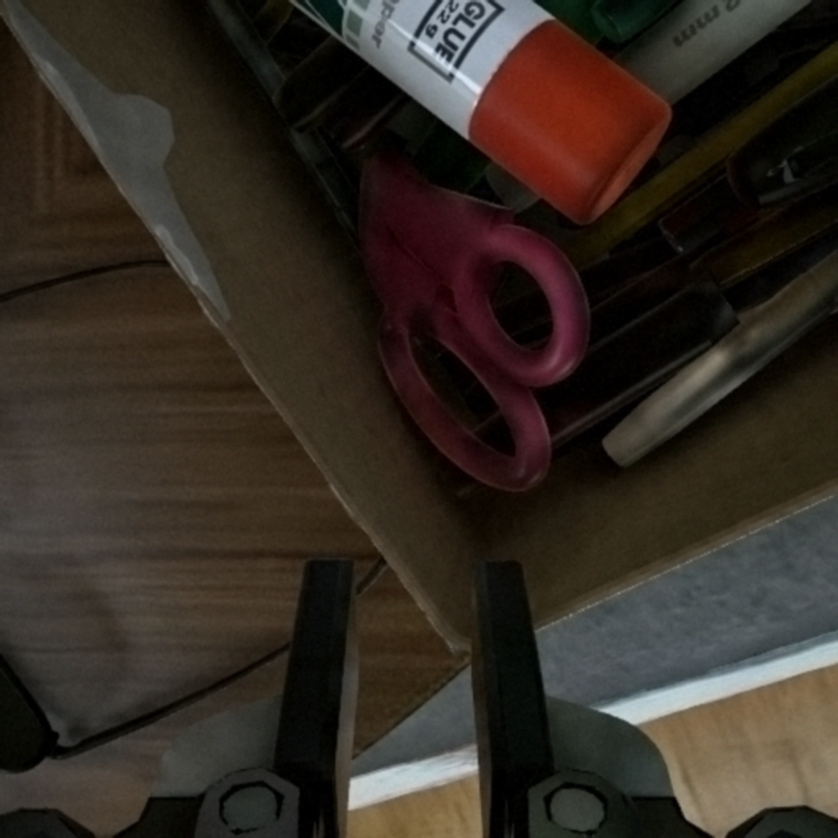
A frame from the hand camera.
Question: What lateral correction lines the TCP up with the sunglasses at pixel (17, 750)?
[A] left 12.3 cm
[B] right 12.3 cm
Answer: [A]

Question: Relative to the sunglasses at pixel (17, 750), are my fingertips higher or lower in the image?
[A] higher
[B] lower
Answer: [A]

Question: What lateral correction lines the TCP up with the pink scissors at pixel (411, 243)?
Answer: left 0.1 cm

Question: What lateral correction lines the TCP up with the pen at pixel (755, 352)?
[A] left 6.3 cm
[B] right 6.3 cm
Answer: [B]

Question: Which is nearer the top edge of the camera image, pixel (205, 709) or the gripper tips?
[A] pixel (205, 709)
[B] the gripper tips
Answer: [B]

